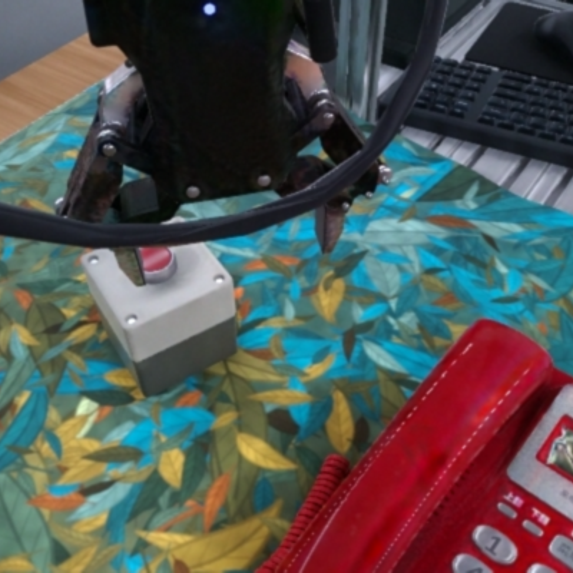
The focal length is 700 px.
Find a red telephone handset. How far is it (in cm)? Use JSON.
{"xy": [479, 357], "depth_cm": 38.3}
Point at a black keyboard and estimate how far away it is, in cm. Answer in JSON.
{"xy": [492, 99], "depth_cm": 67.5}
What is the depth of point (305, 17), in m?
0.245
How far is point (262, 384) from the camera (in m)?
0.480
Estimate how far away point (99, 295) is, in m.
0.449
